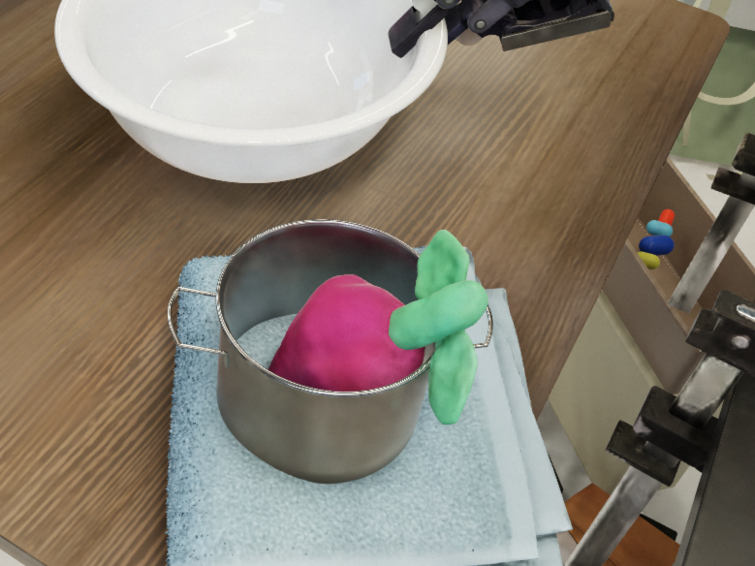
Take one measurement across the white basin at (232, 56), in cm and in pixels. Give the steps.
Physical span: about 20.0 cm
Edge pixels: (58, 52), (446, 52)
Span in pixels = 446 - 58 = 388 px
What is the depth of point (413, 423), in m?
0.417
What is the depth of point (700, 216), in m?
1.190
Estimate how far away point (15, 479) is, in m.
0.431
